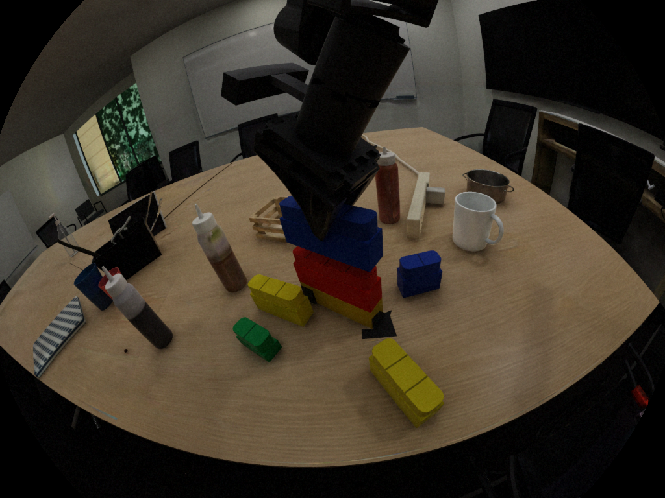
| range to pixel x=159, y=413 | 23.6 centimetres |
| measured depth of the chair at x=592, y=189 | 73.7 centimetres |
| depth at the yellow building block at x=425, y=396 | 18.3 centimetres |
